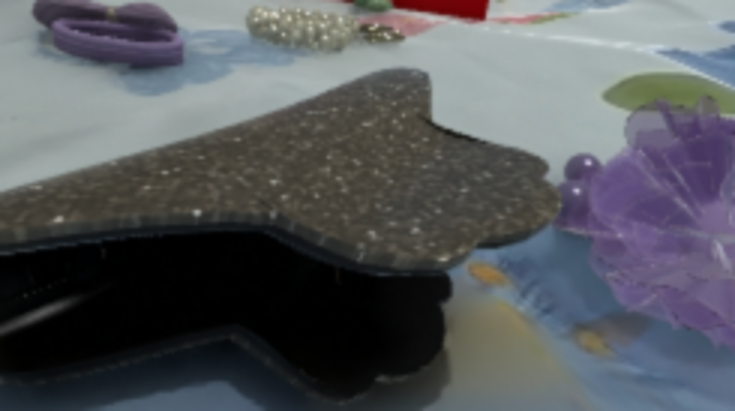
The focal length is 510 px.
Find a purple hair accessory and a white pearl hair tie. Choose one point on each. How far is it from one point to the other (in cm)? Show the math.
Purple hair accessory: at (82, 28), depth ≈ 21.0 cm
White pearl hair tie: at (316, 28), depth ≈ 25.6 cm
Gap across the image ≈ 9.2 cm
Depth gap = 25.6 − 21.0 = 4.6 cm
Straight-line distance = √(gap across the image² + depth gap²) = √(9.2² + 4.6²) = 10.3 cm
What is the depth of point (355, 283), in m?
0.087
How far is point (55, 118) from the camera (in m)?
0.157
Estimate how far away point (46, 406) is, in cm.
6.8
